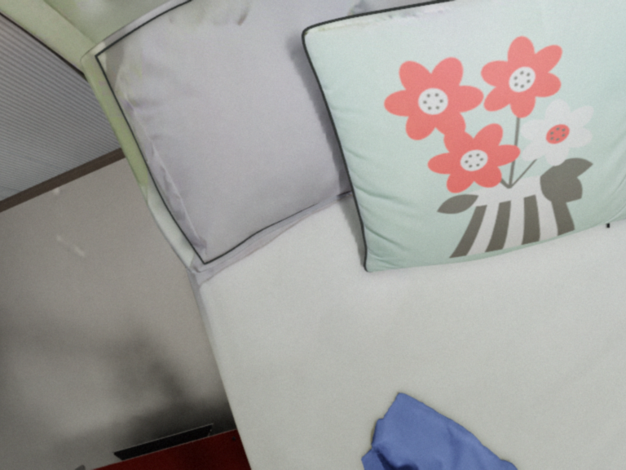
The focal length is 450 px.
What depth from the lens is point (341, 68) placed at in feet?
1.744

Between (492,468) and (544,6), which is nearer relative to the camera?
(544,6)

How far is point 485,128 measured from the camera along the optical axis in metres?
0.555

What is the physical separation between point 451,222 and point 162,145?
45.4 cm

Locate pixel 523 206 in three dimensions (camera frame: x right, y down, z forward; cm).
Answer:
(29.1, -3.9, 63.7)

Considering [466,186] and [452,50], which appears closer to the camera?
[452,50]

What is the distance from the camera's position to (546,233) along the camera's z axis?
67.9 centimetres

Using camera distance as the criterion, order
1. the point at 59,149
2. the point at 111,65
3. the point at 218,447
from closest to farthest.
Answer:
the point at 111,65 → the point at 218,447 → the point at 59,149

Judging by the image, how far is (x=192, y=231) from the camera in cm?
76.8

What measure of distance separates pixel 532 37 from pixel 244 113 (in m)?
0.374

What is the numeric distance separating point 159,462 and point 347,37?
1048 mm

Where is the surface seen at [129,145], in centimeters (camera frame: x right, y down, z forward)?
(-31.2, -15.2, 73.8)

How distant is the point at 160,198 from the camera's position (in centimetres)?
77.2

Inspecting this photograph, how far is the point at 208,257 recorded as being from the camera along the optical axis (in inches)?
31.71

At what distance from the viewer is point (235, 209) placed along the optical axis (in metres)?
0.730

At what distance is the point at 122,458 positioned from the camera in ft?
4.027

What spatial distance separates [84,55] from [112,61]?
0.058 meters
